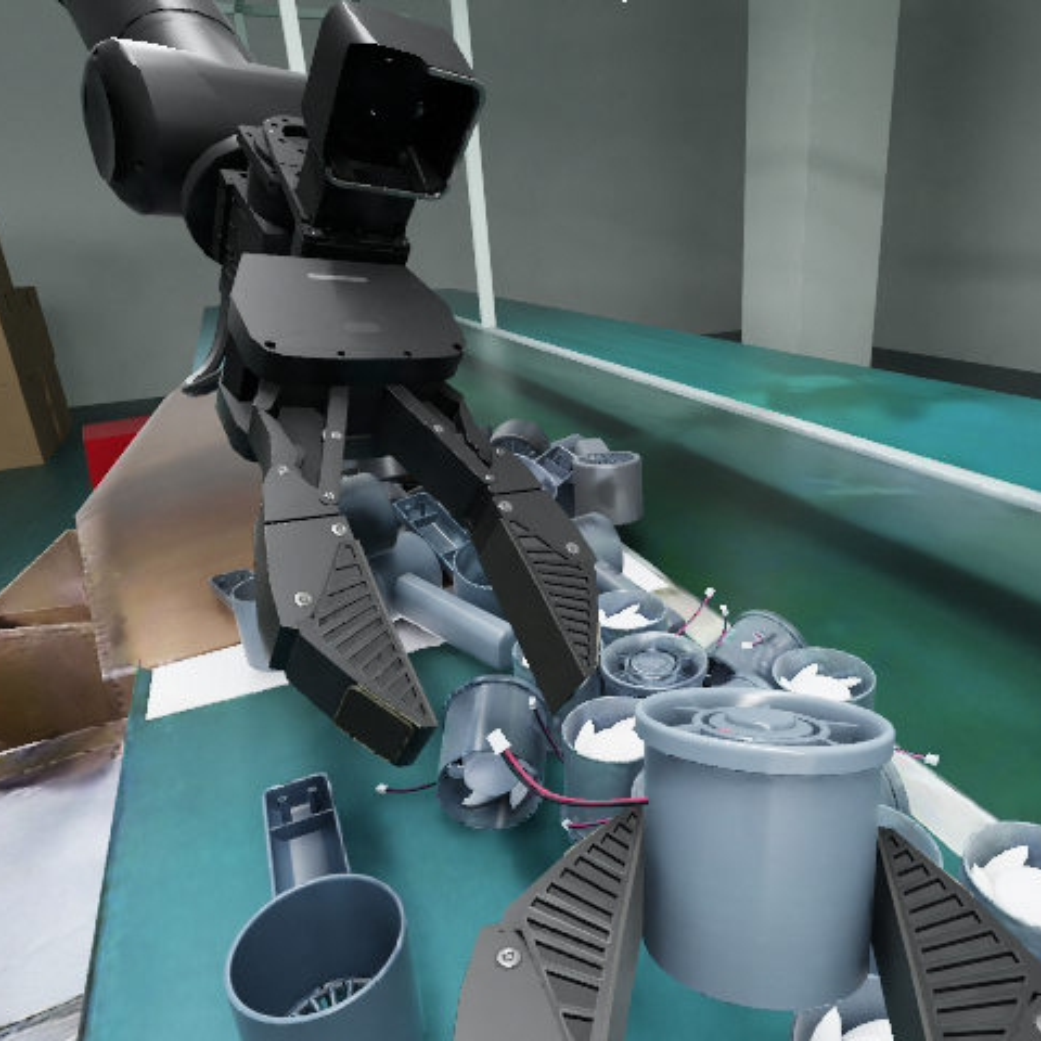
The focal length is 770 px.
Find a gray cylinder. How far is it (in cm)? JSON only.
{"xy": [731, 903], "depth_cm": 16.1}
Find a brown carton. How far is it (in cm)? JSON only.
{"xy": [14, 784], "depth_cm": 83.7}
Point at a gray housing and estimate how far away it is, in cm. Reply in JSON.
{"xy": [315, 957], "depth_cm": 30.5}
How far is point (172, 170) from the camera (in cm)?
35.6
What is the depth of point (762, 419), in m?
1.180
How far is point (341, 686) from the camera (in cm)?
21.2
